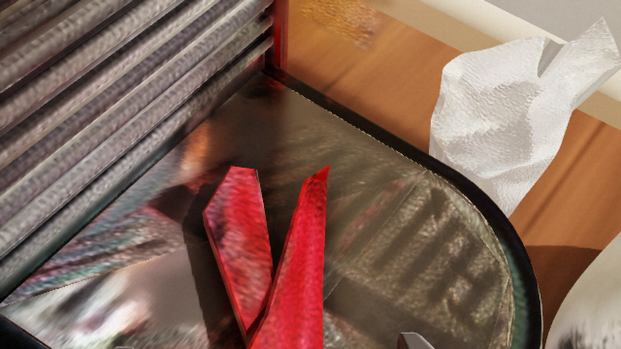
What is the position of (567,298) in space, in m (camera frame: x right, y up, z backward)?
(0.061, -0.030, -0.176)

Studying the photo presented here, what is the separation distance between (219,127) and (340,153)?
0.03m

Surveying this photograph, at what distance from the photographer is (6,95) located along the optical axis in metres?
0.12

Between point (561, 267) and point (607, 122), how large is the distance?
0.08 m

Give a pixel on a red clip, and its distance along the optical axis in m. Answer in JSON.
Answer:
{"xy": [248, 266], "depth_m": 0.136}

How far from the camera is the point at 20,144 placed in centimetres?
12.2

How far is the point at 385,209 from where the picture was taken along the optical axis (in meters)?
0.15

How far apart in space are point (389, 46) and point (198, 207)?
146 millimetres

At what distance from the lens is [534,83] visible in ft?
0.59

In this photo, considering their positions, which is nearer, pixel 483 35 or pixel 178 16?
pixel 178 16

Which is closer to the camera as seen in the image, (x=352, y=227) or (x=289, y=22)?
(x=352, y=227)

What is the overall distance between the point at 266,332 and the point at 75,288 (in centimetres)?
4.1

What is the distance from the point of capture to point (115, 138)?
0.15 m

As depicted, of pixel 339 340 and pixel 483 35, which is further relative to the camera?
pixel 483 35

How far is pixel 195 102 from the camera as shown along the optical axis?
0.16 m

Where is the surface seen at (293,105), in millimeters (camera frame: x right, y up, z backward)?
(-4, 16, -173)

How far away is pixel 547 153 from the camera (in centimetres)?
18.2

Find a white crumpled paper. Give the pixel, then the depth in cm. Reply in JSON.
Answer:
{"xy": [506, 115], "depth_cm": 17.2}

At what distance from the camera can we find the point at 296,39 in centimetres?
27.7
